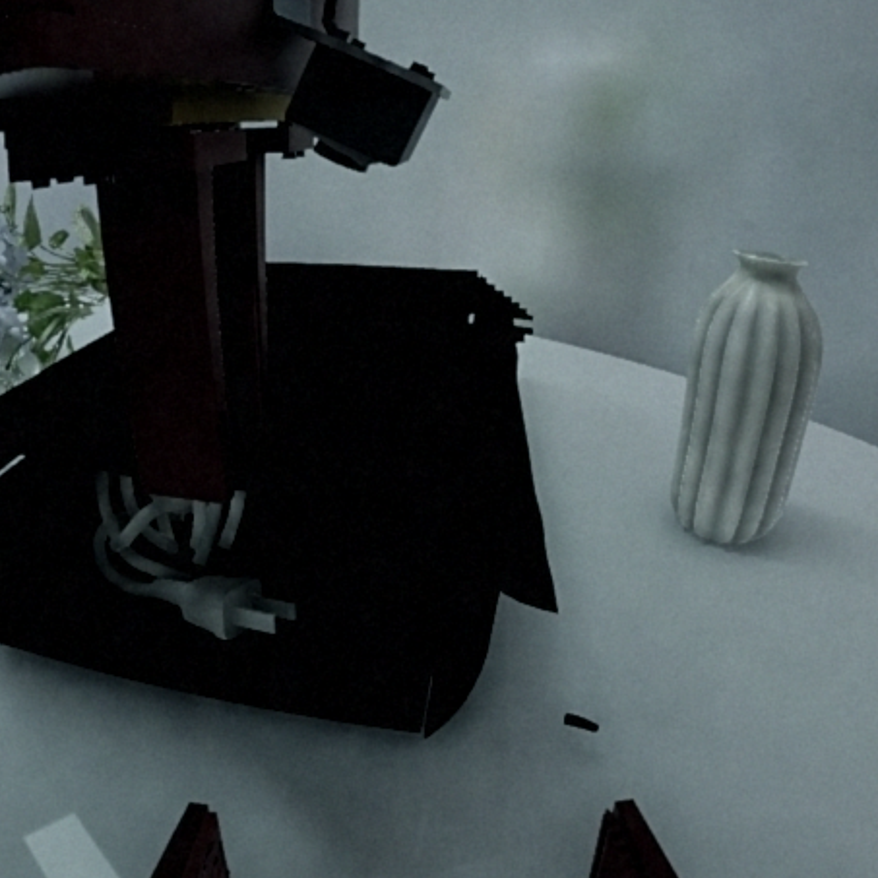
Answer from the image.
In the end effector's own frame, reaching the white ribbed vase takes a move of 5.5 in right, 2.9 in up and 5.7 in forward.
The forward distance from the fingertips along the tool axis to the point at [221, 285] is 2.2 in.
To reach the point at [221, 285], the hand has to go left.
In the pointing direction, the distance still to close between the jaws and the point at [157, 233] is 0.9 in.
Relative to the gripper, the point at [157, 233] is on the left.
